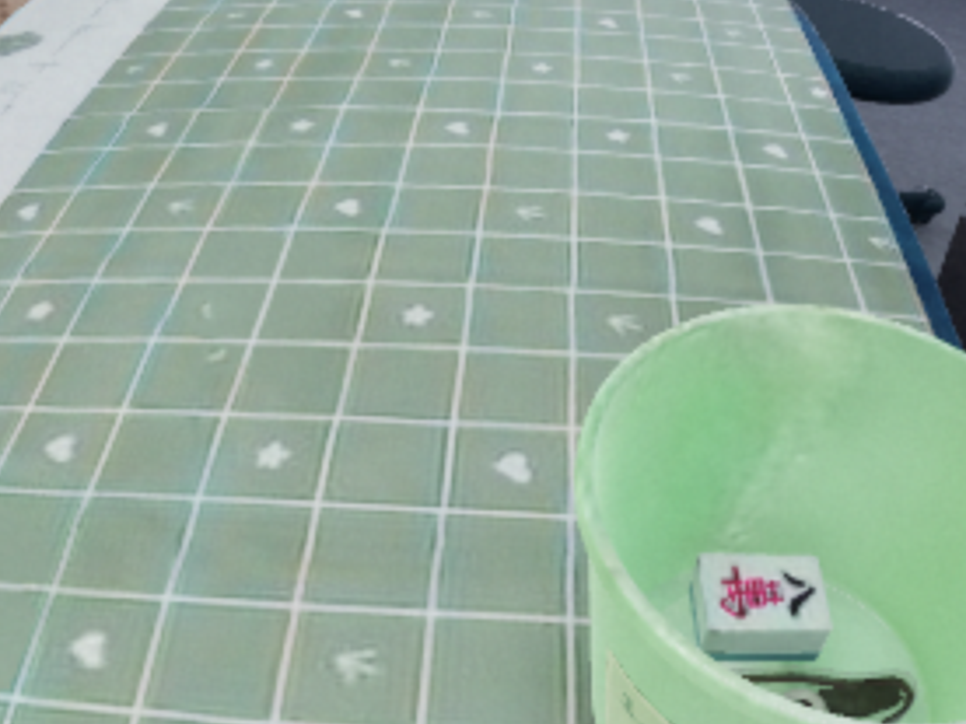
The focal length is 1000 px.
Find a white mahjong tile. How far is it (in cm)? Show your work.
Location: (726, 599)
Opposite edges: (689, 606), (828, 606)
Size in the image = 828 - 689 = 139 px
Actual size: about 4.8 cm
Depth = focal length * actual size / size in the image = 1000 * 4.8 / 139 = 34.5 cm
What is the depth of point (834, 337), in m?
0.30
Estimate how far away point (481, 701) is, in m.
0.33
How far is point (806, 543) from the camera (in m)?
0.36
